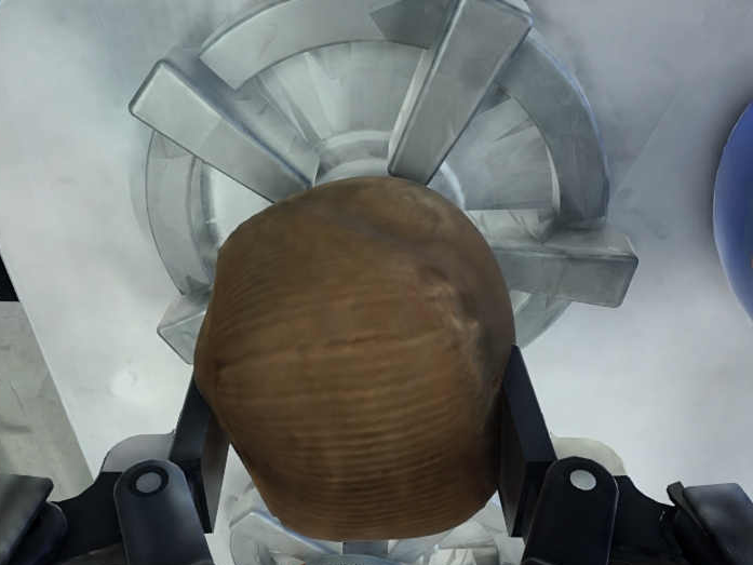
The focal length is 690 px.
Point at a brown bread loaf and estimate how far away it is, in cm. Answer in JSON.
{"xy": [389, 429], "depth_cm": 12.2}
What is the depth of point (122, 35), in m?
0.182
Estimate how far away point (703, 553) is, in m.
0.107
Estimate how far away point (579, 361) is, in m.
0.237
